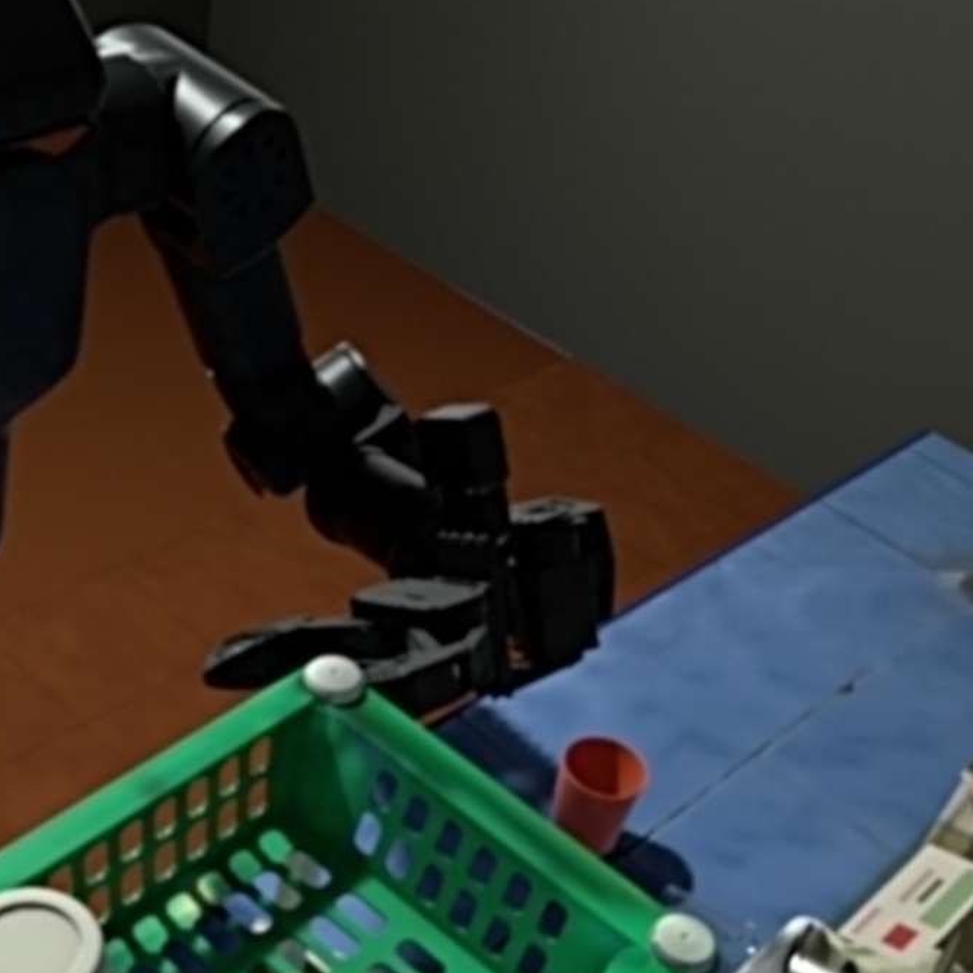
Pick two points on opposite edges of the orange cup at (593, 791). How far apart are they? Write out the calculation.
Actual size ≈ 6.4 cm
Opposite edges: (559, 773), (630, 811)
Apparent size = √((630 - 559)² + (811 - 773)²) = 81 px
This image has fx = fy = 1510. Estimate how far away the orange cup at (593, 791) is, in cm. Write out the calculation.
Depth = focal length × actual size / apparent size = 1510 × 6.4 / 81 = 119.3 cm
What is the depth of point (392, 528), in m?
1.067
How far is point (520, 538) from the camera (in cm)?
93.3
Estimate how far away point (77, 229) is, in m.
0.881
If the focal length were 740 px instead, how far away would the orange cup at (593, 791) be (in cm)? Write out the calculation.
Depth = focal length × actual size / apparent size = 740 × 6.4 / 81 = 58.5 cm
